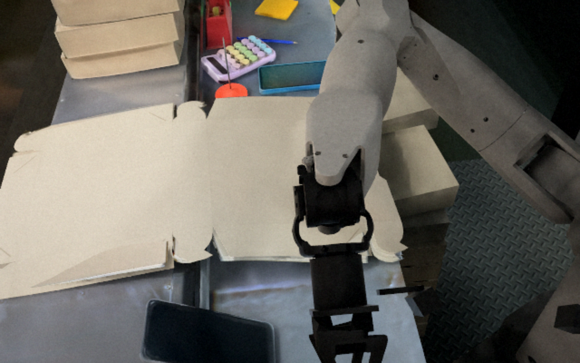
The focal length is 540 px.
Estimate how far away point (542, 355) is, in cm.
95.6
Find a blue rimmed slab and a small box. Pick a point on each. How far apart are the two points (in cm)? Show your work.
Blue rimmed slab: pixel (311, 72), depth ≈ 113.2 cm
Small box: pixel (149, 35), depth ≈ 106.1 cm
Offset in the image plane ≈ 32.6 cm
Depth offset = 113.2 - 106.1 = 7.1 cm
Distance = sqrt(offset in the image plane^2 + depth offset^2) = sqrt(32.6^2 + 7.1^2) = 33.4 cm
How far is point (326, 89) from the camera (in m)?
0.707
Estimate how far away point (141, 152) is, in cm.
92.6
